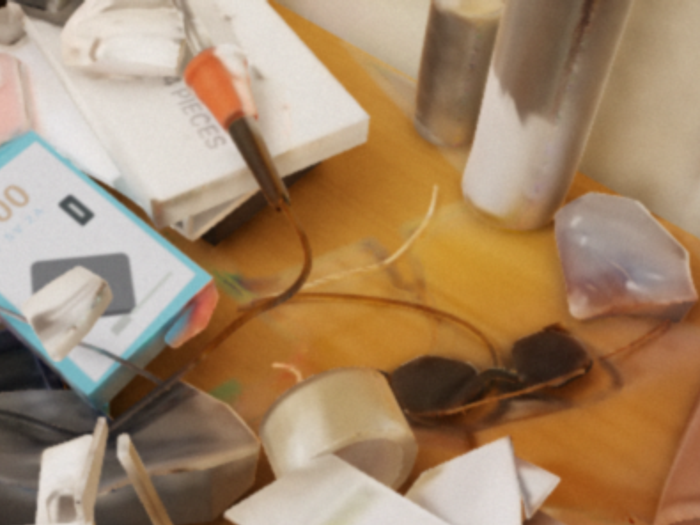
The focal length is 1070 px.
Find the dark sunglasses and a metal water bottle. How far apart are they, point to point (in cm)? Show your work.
Dark sunglasses: at (420, 376), depth ≈ 65.6 cm
Metal water bottle: at (534, 135), depth ≈ 66.7 cm
Difference across the image ≈ 16.7 cm
Depth difference = 66.7 - 65.6 = 1.1 cm
Straight-line distance = sqrt(difference across the image^2 + depth difference^2) = sqrt(16.7^2 + 1.1^2) = 16.7 cm
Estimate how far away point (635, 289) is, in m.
0.67
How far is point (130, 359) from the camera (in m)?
0.61
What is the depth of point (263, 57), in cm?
71.4
